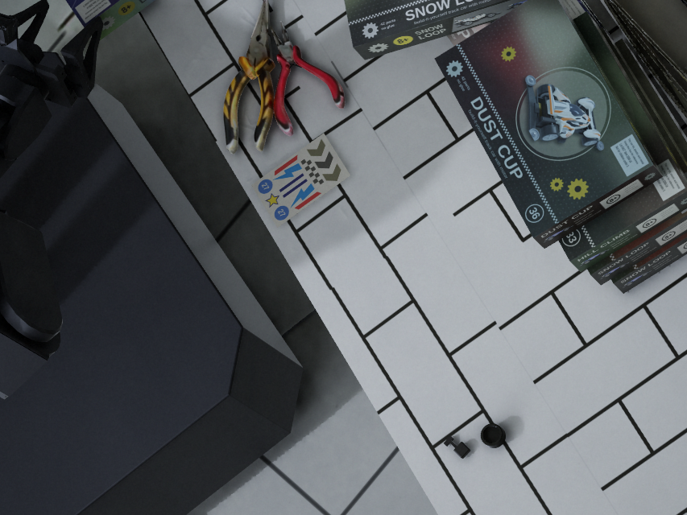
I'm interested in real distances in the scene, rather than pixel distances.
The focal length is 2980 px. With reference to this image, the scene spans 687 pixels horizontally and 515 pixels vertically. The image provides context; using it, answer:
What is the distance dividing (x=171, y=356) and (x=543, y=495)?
798 mm

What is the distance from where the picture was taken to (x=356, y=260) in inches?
125.89

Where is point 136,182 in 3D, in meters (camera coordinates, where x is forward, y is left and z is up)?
(3.805, 0.264, 0.096)

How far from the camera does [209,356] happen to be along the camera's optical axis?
12.136 ft

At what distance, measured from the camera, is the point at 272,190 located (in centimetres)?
325.4

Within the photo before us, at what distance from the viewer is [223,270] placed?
3.862 metres

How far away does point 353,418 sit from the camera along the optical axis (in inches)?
152.92

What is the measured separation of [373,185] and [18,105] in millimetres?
399

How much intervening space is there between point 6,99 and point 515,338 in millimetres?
626

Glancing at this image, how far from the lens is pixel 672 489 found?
9.851ft

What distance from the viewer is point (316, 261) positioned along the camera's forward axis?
3.214 m

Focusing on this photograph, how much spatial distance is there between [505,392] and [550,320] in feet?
0.289

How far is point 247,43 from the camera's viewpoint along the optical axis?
10.892 feet

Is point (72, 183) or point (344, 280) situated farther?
point (72, 183)

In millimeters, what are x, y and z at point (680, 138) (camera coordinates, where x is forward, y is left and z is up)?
(3063, -346, 122)

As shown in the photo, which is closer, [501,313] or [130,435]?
[501,313]

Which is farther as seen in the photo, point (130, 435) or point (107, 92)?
point (107, 92)
